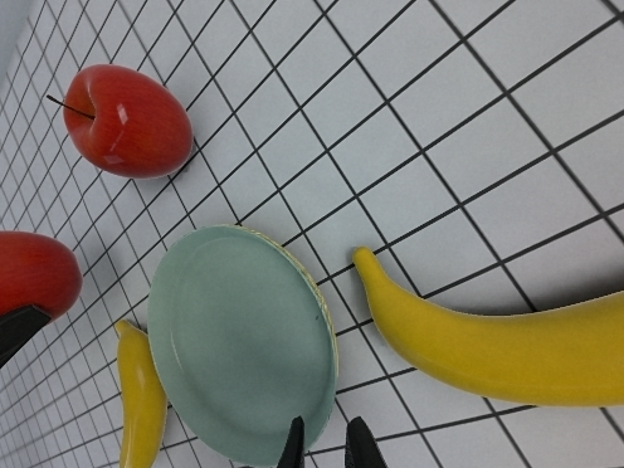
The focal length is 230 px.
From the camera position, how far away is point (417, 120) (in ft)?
0.472

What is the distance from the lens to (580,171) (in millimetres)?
118

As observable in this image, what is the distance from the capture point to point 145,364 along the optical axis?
22.9 centimetres

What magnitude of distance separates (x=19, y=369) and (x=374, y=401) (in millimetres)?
645

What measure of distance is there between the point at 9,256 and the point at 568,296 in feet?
1.130

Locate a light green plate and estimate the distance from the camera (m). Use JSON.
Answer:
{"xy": [223, 355], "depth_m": 0.206}

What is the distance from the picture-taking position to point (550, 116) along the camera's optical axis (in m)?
0.121

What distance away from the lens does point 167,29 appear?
0.218 metres

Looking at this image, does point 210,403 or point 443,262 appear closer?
point 443,262

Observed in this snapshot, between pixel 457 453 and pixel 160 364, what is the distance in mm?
247

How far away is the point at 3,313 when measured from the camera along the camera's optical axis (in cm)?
15.1

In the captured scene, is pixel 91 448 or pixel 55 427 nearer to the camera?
pixel 91 448

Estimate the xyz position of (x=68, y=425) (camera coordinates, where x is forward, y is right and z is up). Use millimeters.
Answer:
(359, -382, -301)

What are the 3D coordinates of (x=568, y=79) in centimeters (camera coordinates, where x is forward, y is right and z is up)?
(11.7, 12.8, 7.7)

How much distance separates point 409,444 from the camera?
160 mm

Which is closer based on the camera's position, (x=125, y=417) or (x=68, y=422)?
(x=125, y=417)

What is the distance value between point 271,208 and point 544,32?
0.186 m

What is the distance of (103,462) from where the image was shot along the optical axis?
32.5cm
